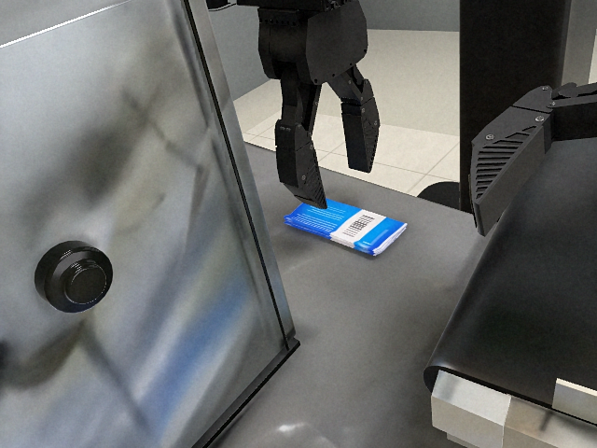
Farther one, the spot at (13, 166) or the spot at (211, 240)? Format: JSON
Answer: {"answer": "spot at (211, 240)"}
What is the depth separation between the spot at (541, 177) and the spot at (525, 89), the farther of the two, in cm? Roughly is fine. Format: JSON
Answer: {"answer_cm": 31}
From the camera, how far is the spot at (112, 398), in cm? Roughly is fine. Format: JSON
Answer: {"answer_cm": 29}
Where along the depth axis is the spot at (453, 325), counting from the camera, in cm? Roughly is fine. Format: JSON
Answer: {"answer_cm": 31}
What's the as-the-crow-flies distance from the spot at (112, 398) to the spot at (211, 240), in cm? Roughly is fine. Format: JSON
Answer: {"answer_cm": 11}
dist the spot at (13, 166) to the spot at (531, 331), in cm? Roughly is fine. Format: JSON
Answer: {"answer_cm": 29}
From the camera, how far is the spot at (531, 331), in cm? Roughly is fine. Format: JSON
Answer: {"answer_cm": 29}
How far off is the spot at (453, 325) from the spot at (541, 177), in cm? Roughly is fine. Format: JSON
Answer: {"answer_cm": 18}
